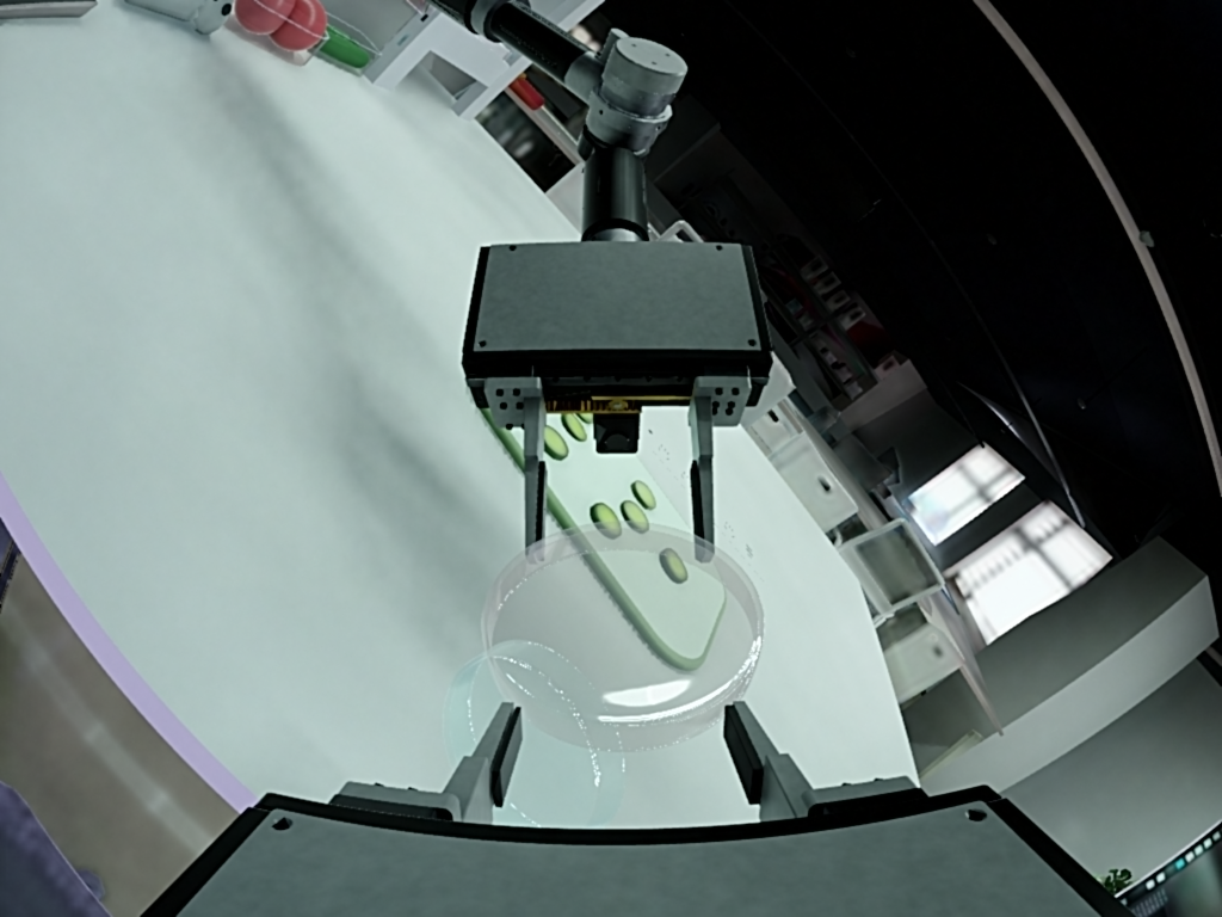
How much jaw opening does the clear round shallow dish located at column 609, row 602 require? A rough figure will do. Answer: 4 in
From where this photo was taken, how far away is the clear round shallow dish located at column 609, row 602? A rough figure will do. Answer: 9 in
